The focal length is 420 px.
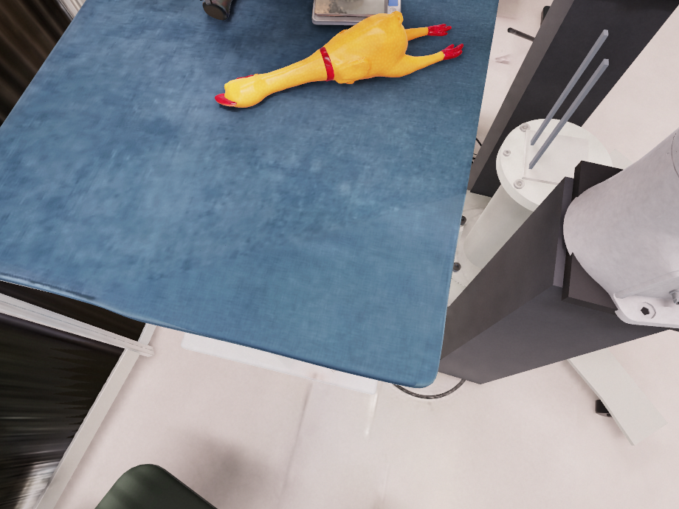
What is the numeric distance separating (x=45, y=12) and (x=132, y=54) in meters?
0.20

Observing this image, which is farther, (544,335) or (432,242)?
(544,335)

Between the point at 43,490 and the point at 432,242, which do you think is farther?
the point at 43,490

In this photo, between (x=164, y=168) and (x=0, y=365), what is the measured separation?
0.48 metres

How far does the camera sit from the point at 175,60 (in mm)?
578

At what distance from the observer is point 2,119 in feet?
1.99

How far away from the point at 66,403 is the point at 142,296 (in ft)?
2.04

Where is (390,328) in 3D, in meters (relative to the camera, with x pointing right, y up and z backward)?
(0.052, -0.076, -0.435)

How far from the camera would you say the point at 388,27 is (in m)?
0.51

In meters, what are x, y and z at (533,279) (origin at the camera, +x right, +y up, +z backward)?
(0.234, -0.031, -0.514)

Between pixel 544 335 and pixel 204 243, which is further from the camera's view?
pixel 544 335

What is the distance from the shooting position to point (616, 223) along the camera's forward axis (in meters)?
0.40

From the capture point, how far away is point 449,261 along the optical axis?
18.19 inches

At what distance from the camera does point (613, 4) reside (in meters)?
0.66

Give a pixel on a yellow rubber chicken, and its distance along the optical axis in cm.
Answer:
(387, 57), 52.7 cm

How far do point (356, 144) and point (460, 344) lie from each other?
0.48 metres

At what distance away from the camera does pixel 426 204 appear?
1.603 ft

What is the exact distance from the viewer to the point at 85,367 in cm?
89.3
